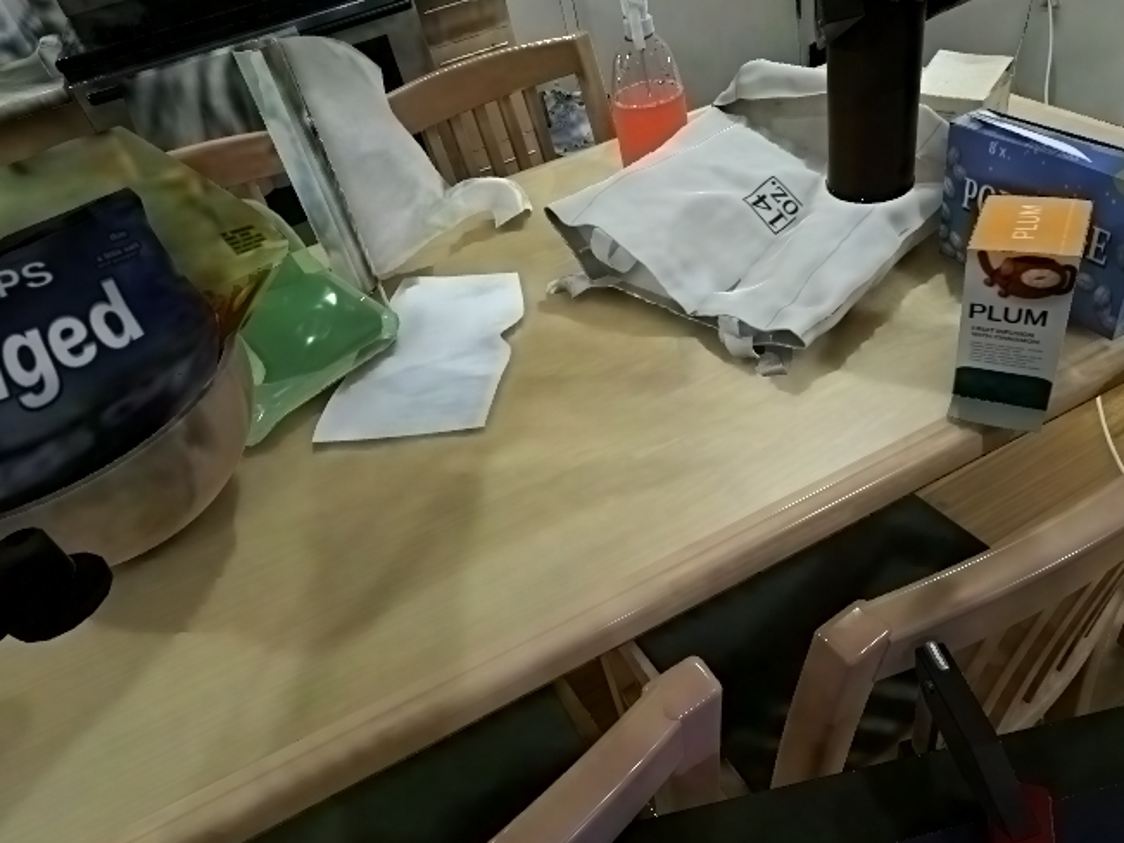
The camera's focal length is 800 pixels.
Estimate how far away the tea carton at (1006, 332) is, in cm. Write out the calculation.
Physical size ≈ 17.4 cm
Endpoints: (986, 424), (1037, 195)
Apparent size = √((1037 - 986)² + (424 - 195)²) = 235 px
Depth = focal length × physical size / apparent size = 800 × 17.4 / 235 = 59.2 cm
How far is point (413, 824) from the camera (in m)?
0.775
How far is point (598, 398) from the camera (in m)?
0.712
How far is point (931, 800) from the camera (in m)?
0.375
